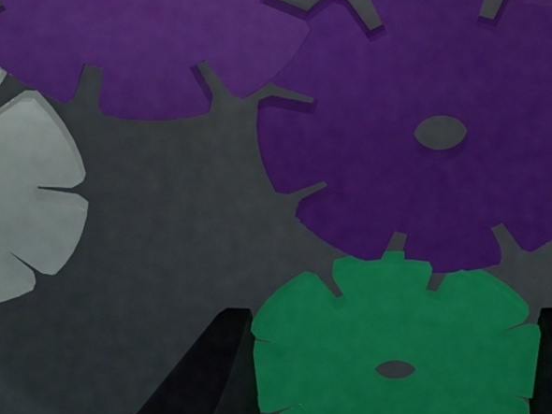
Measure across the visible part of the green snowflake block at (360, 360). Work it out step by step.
Actual span: about 3.0 cm
Endpoints: (254, 360), (537, 360)
Span in pixels = 537 - 254 = 283 px
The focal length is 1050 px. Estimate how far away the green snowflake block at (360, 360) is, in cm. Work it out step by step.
Depth = focal length * actual span / span in pixels = 1050 * 3.0 / 283 = 11.1 cm
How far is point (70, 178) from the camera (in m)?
0.10
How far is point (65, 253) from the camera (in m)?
0.10
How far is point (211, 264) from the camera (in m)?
0.11
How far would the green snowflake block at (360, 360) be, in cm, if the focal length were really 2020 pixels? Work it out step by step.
Depth = focal length * actual span / span in pixels = 2020 * 3.0 / 283 = 21.4 cm
